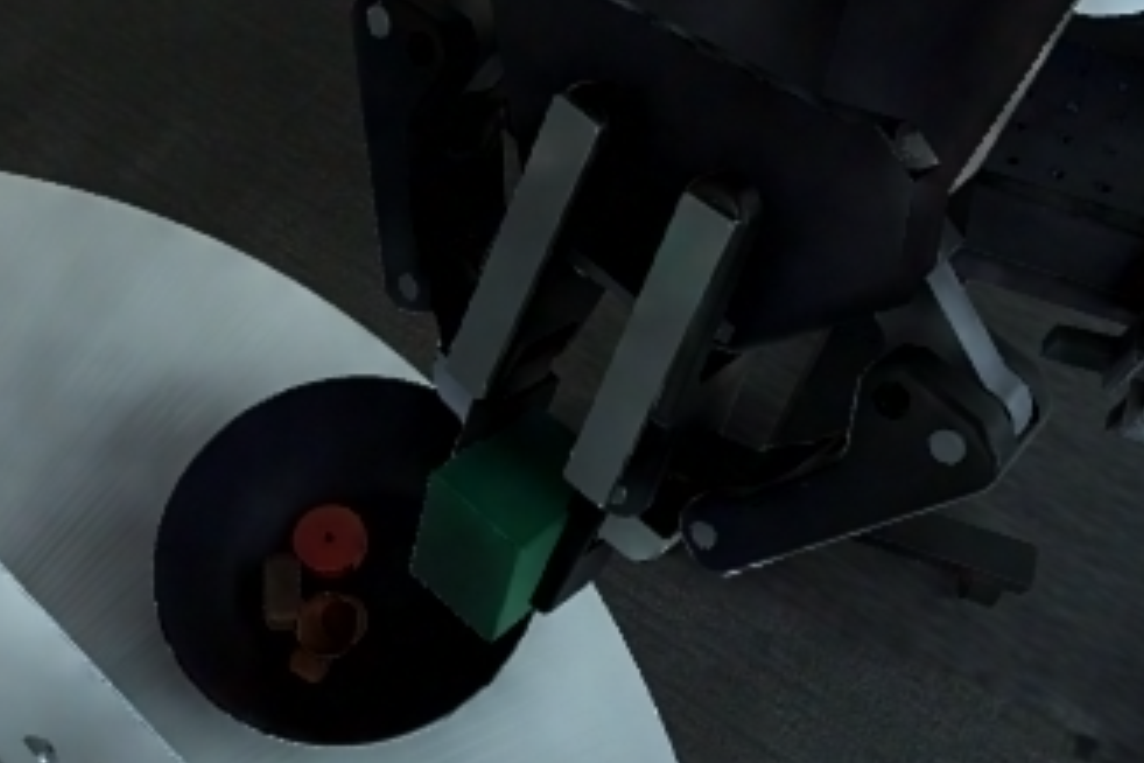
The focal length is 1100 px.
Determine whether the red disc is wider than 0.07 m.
no
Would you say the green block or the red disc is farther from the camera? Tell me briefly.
The red disc sits farther back.
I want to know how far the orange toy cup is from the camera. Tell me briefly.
0.525 m or so.
